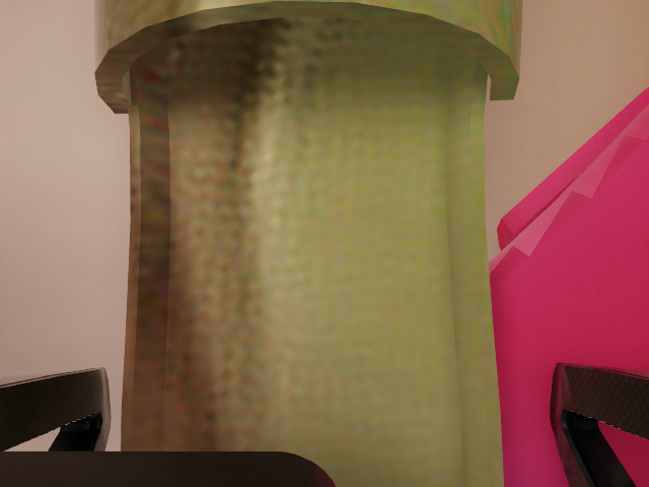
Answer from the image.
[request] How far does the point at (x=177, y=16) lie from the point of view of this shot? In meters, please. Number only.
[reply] 0.094
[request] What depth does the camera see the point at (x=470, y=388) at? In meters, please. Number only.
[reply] 0.123
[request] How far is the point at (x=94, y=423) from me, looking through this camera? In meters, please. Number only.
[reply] 0.129
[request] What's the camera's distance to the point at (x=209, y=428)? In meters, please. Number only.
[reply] 0.130
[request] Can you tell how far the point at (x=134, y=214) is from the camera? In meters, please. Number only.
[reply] 0.130
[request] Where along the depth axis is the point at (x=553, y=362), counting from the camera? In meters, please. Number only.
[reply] 0.141
